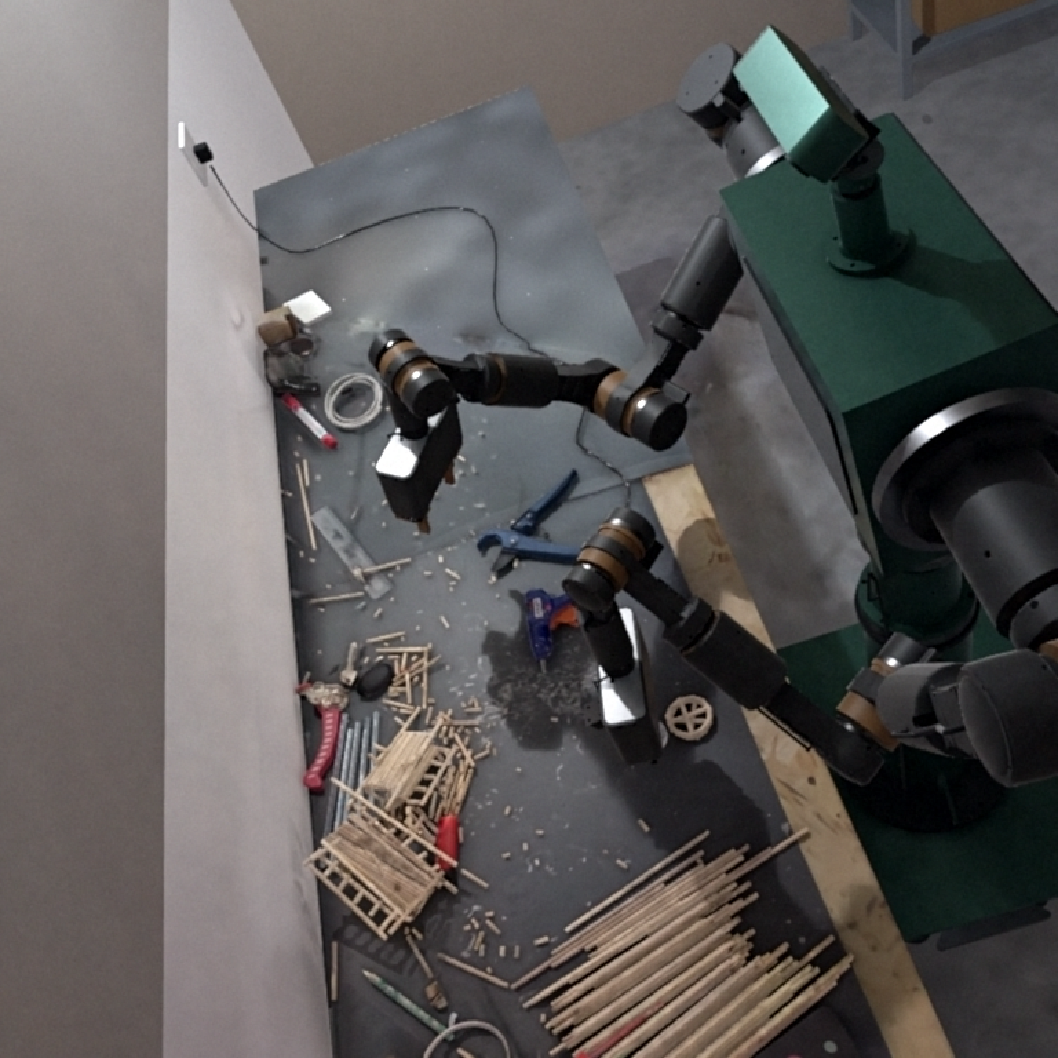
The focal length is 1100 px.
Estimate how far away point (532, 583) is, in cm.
150.3
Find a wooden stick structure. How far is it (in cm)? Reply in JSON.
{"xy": [398, 784], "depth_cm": 131.2}
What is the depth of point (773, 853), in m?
1.183
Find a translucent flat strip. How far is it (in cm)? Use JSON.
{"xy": [328, 525], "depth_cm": 167.9}
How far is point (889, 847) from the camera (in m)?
1.592
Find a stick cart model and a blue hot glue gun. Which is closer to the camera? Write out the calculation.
Stick cart model: pixel (404, 896), depth ≈ 125.0 cm
Blue hot glue gun: pixel (542, 612), depth ≈ 144.2 cm
Depths: 125.0 < 144.2
Answer: stick cart model
